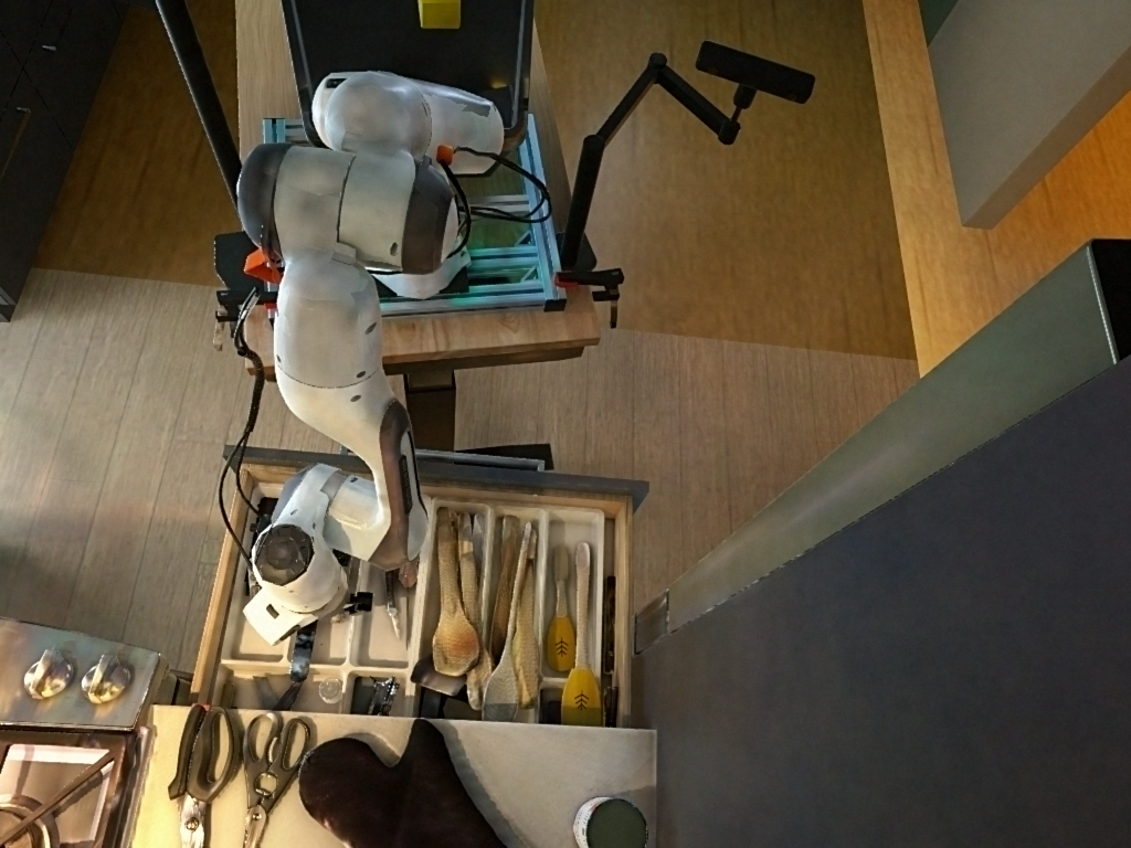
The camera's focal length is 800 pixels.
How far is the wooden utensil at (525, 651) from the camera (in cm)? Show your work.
Physical size ≈ 23.6 cm
Endpoints: (525, 558), (525, 709)
Size in pixels = 709 - 558 = 151 px
Distance = focal length · physical size / size in pixels = 800 · 23.6 / 151 = 125.0 cm
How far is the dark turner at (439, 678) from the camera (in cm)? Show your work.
Physical size ≈ 8.0 cm
Endpoints: (415, 663), (459, 691)
Size in pixels = √((459 - 415)² + (691 - 663)²) = 52 px
Distance = focal length · physical size / size in pixels = 800 · 8.0 / 52 = 123.1 cm
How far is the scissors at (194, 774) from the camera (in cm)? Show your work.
Physical size ≈ 6.4 cm
Endpoints: (176, 769), (227, 783)
Size in pixels = √((227 - 176)² + (783 - 769)²) = 53 px
Distance = focal length · physical size / size in pixels = 800 · 6.4 / 53 = 96.6 cm
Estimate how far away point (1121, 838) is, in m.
0.324
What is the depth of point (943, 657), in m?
0.457
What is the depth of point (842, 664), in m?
0.579
